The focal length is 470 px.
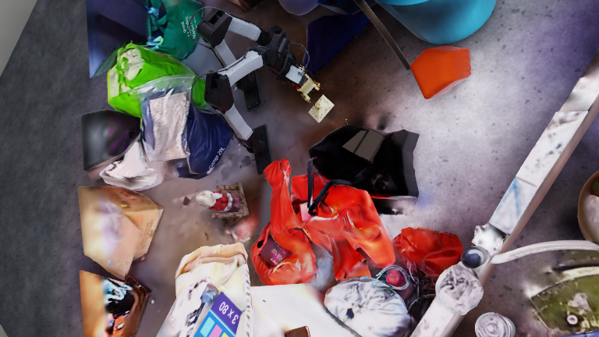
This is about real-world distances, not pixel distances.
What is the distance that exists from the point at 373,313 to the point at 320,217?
1.193ft

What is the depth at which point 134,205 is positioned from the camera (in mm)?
2320

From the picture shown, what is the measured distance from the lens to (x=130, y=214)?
2.294 metres

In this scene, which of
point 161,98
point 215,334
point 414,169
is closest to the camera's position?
point 215,334

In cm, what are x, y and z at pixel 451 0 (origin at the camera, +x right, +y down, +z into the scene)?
(46.4, -51.1, 142.2)

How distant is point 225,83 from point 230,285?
0.698m

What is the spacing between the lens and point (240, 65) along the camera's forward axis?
168.7 cm

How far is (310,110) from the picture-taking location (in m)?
1.988

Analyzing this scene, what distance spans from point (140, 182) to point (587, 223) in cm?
185.4

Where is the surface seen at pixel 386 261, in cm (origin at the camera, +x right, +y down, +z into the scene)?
(30.3, 32.5, 163.1)

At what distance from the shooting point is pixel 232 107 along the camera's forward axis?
5.663 feet

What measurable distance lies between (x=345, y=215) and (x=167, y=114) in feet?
3.216

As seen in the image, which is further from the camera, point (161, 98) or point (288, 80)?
point (161, 98)

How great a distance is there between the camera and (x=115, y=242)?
7.193 ft

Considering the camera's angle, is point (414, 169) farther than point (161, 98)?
No

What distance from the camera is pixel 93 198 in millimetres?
2288

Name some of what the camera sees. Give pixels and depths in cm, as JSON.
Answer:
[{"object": "tan cardboard box", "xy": [122, 214], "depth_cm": 227.4}, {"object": "orange-red block", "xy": [440, 62], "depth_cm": 159.1}]

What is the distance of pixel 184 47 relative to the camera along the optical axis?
2369 mm
